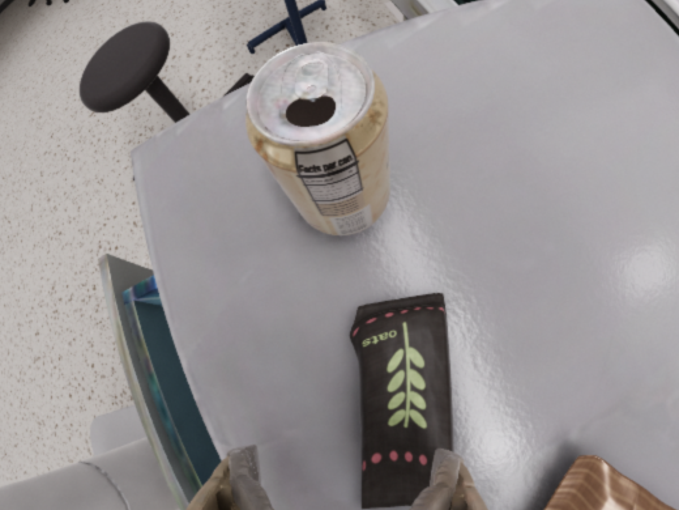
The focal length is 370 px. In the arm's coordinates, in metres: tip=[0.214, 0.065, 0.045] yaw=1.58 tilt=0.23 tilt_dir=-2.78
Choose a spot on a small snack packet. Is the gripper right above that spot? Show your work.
Small snack packet: at (413, 415)
Spot straight below the gripper: (355, 436)
Offset right in the picture ≈ 0.036 m
Offset up in the picture ≈ 0.019 m
Picture right, in the arm's axes = (cos(yaw), sin(yaw)) = (cos(1.58), sin(1.58)) = (-0.009, 1.000)
Picture up, in the arm's axes = (-sin(yaw), cos(yaw)) = (-1.000, -0.009)
Move = offset right × picture right + offset up × picture up = 0.036 × (-0.009, 1.000) + 0.019 × (-1.000, -0.009) = (-0.019, 0.036) m
New position = tip + move = (0.214, 0.065) + (-0.019, 0.036) = (0.195, 0.101) m
Length of the move = √((-0.019)² + 0.036²) = 0.041 m
Lined up (within 0.02 m)? 0.041 ≥ 0.02, so no
